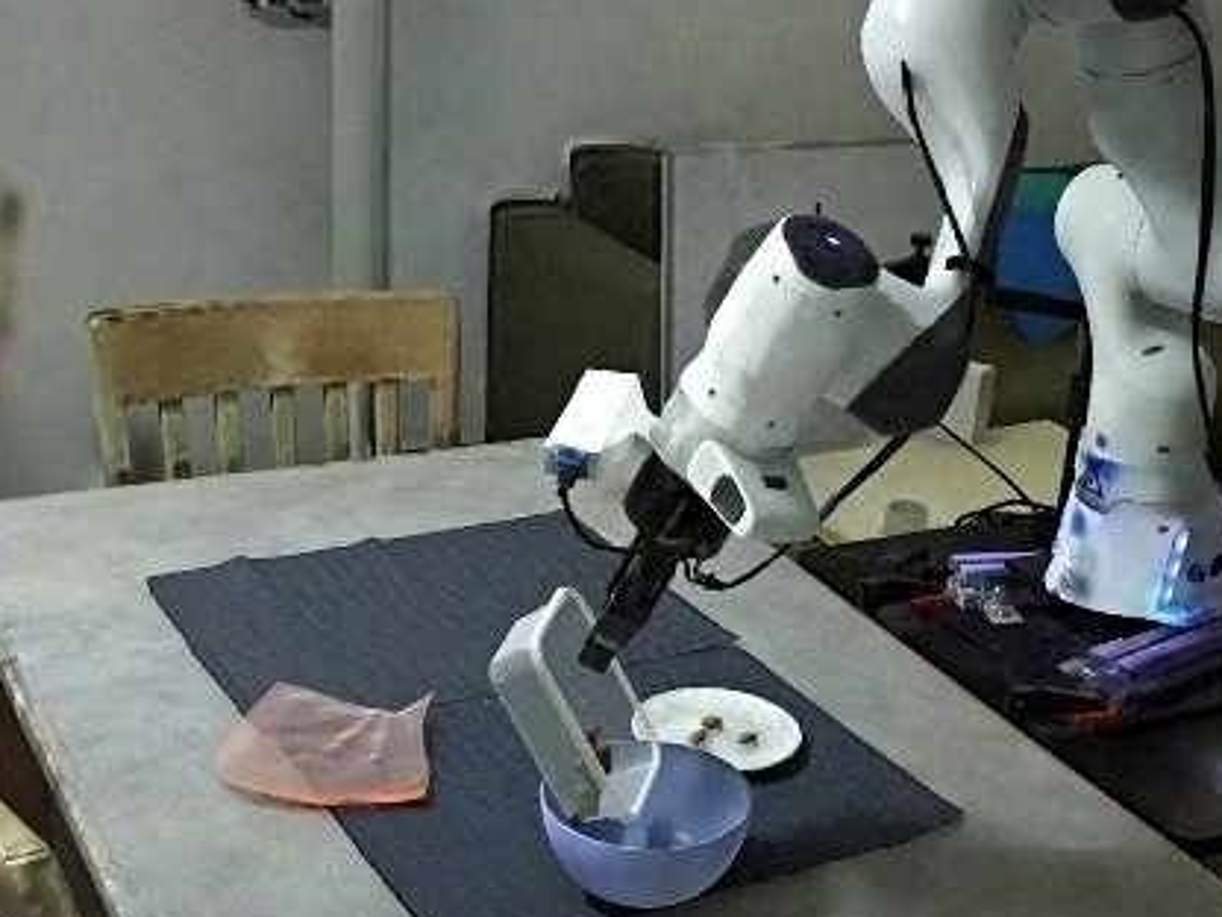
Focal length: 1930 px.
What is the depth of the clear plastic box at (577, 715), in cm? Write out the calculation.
Physical size ≈ 15.8 cm
Endpoints: (524, 617), (634, 819)
Apparent size = √((634 - 524)² + (819 - 617)²) = 230 px
Depth = focal length × physical size / apparent size = 1930 × 15.8 / 230 = 132.6 cm
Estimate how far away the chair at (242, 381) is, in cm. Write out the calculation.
Physical size ≈ 42.0 cm
Endpoints: (94, 399), (460, 357)
Apparent size = √((460 - 94)² + (399 - 357)²) = 368 px
Depth = focal length × physical size / apparent size = 1930 × 42.0 / 368 = 220.3 cm
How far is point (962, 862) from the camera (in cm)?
144.9
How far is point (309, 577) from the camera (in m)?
1.81
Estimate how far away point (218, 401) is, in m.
2.15
